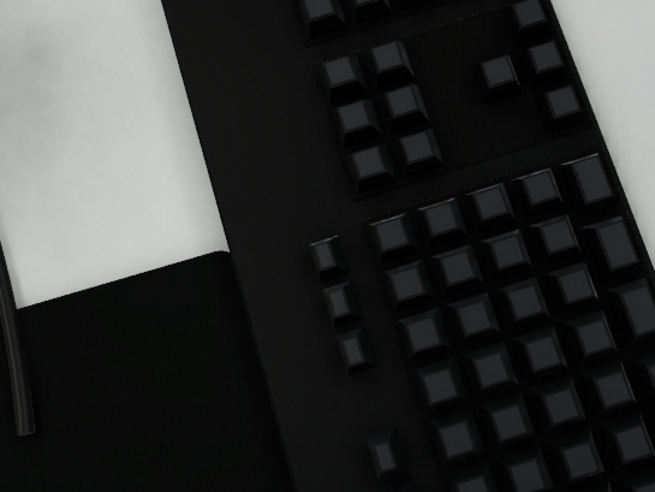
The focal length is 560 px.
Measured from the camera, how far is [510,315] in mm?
197

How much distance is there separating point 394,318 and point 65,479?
0.143m

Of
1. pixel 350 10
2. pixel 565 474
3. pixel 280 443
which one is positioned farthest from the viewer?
pixel 350 10

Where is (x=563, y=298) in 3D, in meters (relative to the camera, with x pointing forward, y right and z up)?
(0.193, 0.086, -0.019)

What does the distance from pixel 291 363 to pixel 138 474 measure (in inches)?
2.95

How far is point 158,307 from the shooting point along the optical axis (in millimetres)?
235

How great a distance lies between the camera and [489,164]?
0.707ft

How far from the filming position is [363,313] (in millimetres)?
212

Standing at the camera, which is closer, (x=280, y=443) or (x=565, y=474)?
(x=565, y=474)

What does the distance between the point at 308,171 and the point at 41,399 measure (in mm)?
140

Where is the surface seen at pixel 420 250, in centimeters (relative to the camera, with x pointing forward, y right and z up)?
(21.2, 3.6, -0.2)

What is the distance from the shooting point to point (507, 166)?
21.4cm

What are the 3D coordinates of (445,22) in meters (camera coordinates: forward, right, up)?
(0.230, 0.049, 0.091)

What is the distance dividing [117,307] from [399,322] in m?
0.116

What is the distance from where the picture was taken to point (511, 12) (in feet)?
0.721

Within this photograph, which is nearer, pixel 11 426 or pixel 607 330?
pixel 607 330

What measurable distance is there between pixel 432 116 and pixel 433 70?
0.064 feet

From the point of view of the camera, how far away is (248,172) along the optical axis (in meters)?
0.231

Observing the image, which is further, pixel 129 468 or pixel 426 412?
pixel 129 468

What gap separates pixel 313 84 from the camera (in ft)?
0.767

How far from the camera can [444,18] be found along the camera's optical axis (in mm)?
231

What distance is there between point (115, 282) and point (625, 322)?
0.658 ft

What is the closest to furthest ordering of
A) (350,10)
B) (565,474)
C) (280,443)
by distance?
(565,474), (280,443), (350,10)
